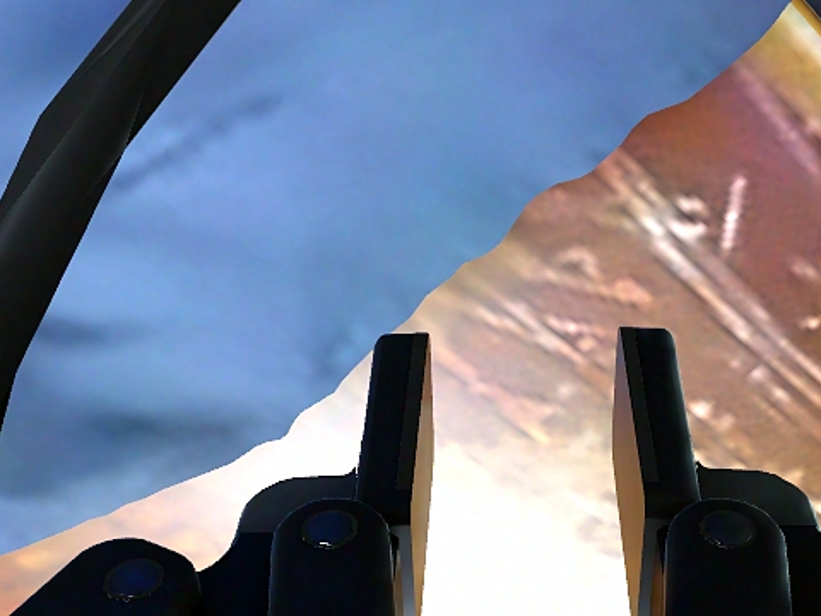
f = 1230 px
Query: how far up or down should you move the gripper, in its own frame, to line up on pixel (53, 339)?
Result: Move 116 millimeters down.
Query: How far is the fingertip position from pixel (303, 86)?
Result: About 217 millimeters.
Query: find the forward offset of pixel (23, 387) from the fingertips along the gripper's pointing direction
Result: Around 189 millimeters forward.
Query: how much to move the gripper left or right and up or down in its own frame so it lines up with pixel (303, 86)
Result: It's 62 millimeters left and 37 millimeters down.
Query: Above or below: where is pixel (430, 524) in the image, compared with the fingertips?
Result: In the image, pixel (430, 524) is below the fingertips.
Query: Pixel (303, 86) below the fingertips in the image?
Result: No.
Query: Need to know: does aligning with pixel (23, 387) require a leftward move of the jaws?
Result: yes
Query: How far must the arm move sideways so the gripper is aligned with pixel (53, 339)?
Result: About 147 millimeters left, I think.
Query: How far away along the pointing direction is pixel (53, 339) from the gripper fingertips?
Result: 190 millimeters forward.
